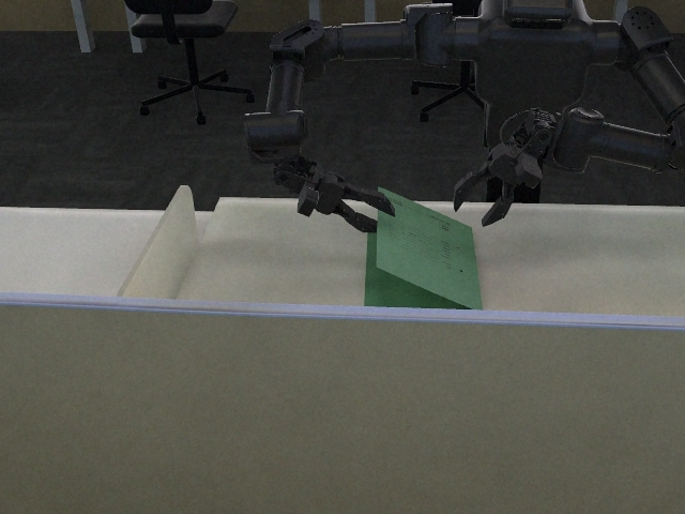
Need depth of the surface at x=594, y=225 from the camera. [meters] Roughly 2.25 metres from the viewpoint.
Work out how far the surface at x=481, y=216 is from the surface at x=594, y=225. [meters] Somewhere around 0.28 metres.
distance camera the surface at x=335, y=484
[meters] 1.75 metres, roughly.
